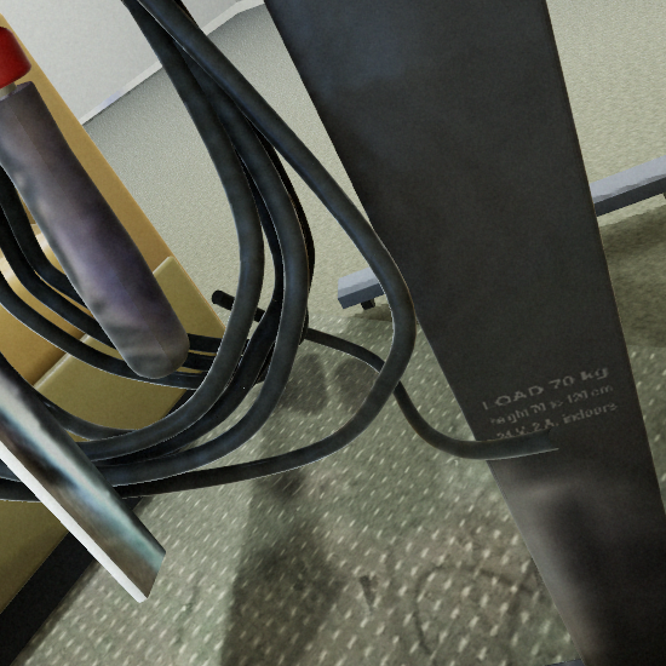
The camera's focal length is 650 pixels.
Question: hey which is further back, the surface at column 423, row 131 or the surface at column 581, row 533
Answer: the surface at column 581, row 533

Question: hey which is further back, the surface at column 401, row 268 or the surface at column 595, row 460
Answer: the surface at column 595, row 460

Question: hey which is further back, the surface at column 313, row 660 or the surface at column 273, row 309
Answer: the surface at column 313, row 660

Question: what is distance of the surface at column 260, row 331 to the camera
Give it in inches.
Answer: ~7.9 inches

Question: What distance separates the surface at column 423, row 131 from the surface at column 260, row 331, in inches?
Answer: ~3.3 inches

Question: Find the real distance, not the image one, between the surface at column 581, row 533 and the surface at column 595, row 460. Give it in inches.
Answer: ~2.3 inches

